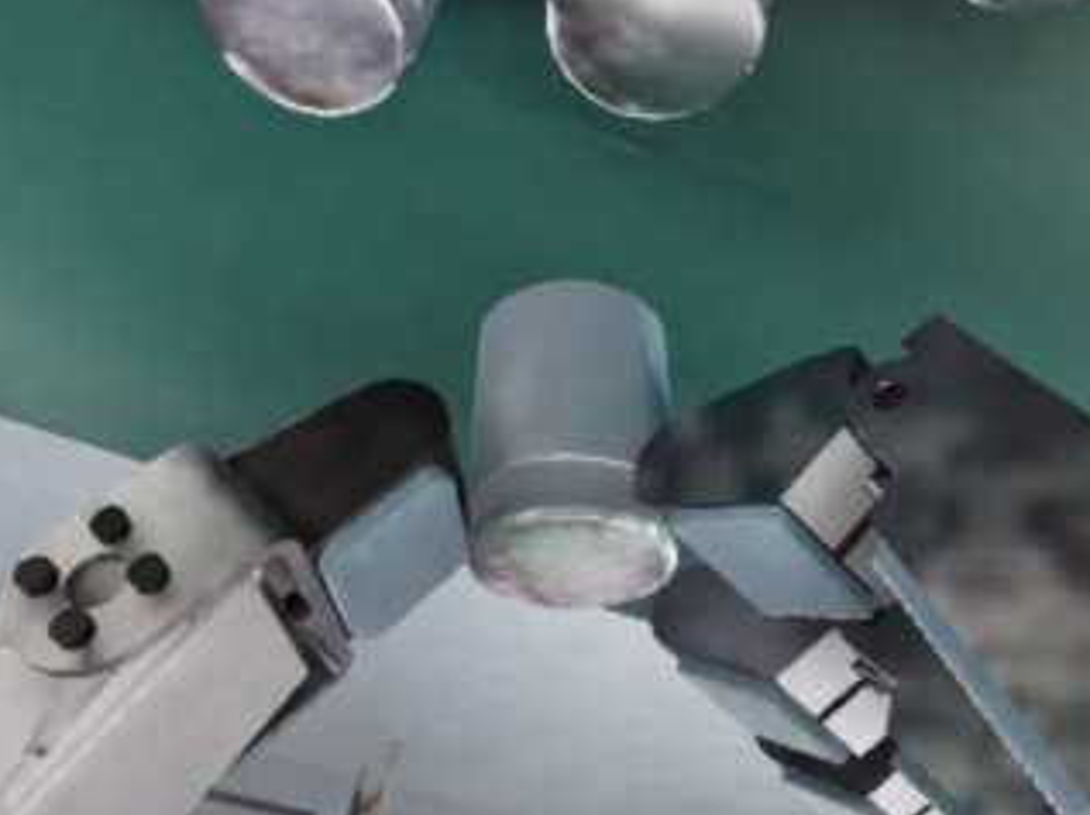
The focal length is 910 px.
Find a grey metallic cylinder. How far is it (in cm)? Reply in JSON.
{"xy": [582, 534], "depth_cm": 11.7}
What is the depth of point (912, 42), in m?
0.161
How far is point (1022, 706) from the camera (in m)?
0.067
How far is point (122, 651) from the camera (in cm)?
8.8
